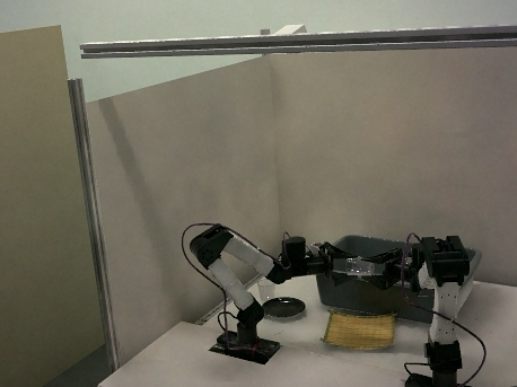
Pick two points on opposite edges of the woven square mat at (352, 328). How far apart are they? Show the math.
True size ≈ 21.6 cm
Edges: (326, 328), (394, 330)
Size in pixels = √((394 − 326)² + (330 − 328)²) = 68 px
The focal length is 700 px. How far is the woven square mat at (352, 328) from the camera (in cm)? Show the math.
Depth = focal length × true size / size in pixels = 700 × 21.6 / 68 = 222.4 cm
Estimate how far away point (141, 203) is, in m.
2.21
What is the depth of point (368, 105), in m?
2.64
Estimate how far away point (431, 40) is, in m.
1.42
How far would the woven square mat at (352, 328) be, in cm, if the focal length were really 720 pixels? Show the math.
Depth = focal length × true size / size in pixels = 720 × 21.6 / 68 = 228.7 cm
